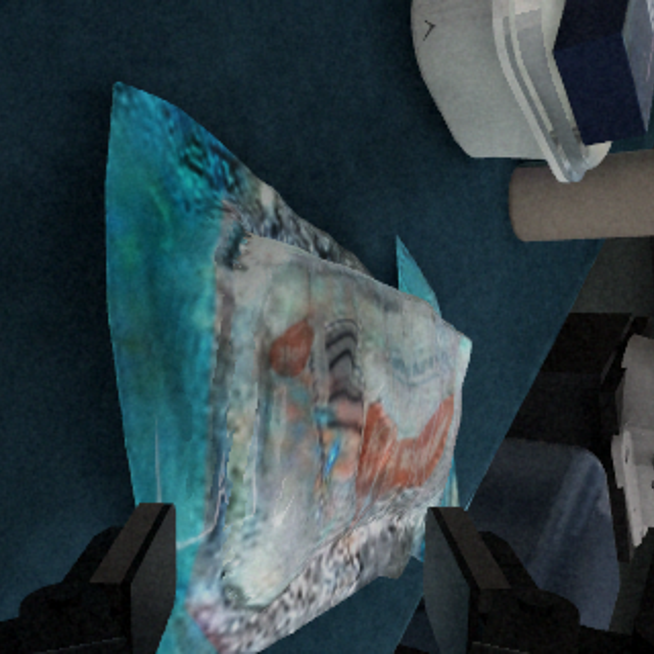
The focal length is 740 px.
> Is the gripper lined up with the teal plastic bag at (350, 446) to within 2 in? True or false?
true
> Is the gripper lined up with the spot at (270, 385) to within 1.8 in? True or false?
true
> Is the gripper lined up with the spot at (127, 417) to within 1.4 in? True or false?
false
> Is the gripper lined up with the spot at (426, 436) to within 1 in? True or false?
false
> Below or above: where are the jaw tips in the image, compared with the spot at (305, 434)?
below
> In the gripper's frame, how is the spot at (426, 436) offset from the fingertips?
2.0 in right / 0.7 in down / 5.7 in forward
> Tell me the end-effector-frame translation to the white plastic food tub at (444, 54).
2.7 in right / 5.8 in up / 9.0 in forward
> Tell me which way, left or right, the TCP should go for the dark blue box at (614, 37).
right
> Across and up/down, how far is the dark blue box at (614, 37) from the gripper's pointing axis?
4.8 in right / 5.5 in up
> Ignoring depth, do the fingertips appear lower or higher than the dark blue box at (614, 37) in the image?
lower
